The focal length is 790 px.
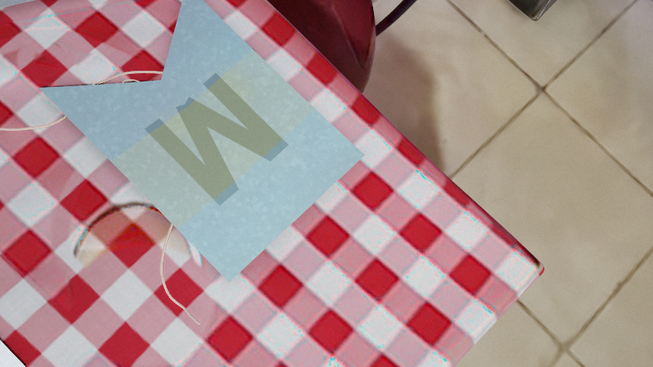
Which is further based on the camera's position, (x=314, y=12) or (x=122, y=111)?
(x=314, y=12)

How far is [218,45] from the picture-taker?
1.586 feet

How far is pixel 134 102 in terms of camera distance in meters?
0.46

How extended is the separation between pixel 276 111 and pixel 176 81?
0.203 ft

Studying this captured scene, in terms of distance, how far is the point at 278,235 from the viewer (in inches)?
17.70

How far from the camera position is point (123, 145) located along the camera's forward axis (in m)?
0.45

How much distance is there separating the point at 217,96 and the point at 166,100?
0.03 meters

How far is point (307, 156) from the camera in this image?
46.8 centimetres

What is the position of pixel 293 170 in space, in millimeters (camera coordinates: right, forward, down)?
(-20, 464, -8)

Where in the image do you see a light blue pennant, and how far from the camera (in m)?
(209,127), 0.464 m

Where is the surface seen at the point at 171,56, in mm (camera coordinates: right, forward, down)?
(-93, 476, -76)

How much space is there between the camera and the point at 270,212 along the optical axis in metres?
0.45

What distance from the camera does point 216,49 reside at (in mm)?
482

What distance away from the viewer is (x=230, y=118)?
18.44 inches

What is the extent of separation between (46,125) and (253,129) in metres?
0.12

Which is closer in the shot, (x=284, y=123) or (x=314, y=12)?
(x=284, y=123)

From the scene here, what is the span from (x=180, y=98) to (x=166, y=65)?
23mm
